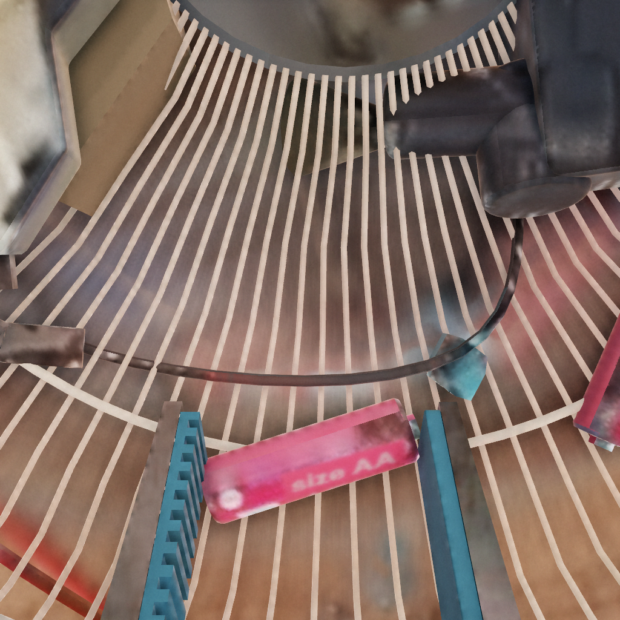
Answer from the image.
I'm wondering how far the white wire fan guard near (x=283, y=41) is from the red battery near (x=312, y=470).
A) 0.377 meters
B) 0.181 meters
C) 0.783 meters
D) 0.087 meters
D
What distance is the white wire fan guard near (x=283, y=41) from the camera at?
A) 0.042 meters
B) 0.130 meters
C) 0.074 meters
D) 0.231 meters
B
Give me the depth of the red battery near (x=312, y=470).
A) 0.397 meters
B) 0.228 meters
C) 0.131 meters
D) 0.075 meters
C
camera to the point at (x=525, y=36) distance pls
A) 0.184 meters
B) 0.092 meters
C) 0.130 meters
C
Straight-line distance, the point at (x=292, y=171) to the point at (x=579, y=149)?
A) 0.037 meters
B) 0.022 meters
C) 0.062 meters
C
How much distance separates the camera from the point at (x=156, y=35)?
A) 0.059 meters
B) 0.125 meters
B
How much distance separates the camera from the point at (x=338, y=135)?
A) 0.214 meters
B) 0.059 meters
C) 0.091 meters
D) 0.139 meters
D
